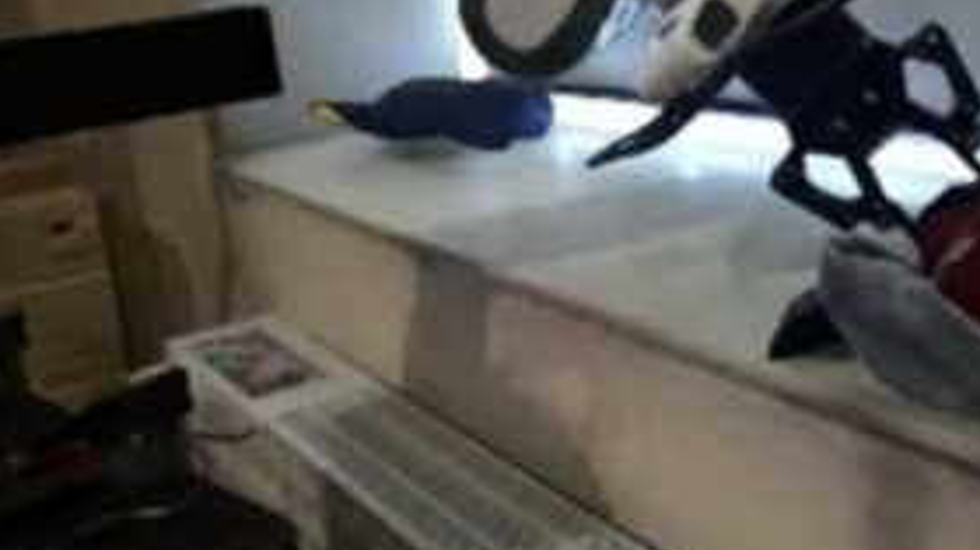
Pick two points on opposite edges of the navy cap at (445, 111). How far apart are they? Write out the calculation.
Actual size ~ 27.0 cm
Edges: (311, 101), (552, 120)
Size in the image = sqrt((552 - 311)**2 + (120 - 101)**2) = 242 px
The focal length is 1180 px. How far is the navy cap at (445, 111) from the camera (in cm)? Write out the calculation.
Distance = focal length * actual size / size in the image = 1180 * 27.0 / 242 = 131.7 cm
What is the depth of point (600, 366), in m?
0.835
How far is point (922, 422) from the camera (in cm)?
57.9
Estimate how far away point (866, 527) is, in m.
0.650
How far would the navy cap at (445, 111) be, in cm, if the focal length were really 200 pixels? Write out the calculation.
Distance = focal length * actual size / size in the image = 200 * 27.0 / 242 = 22.3 cm
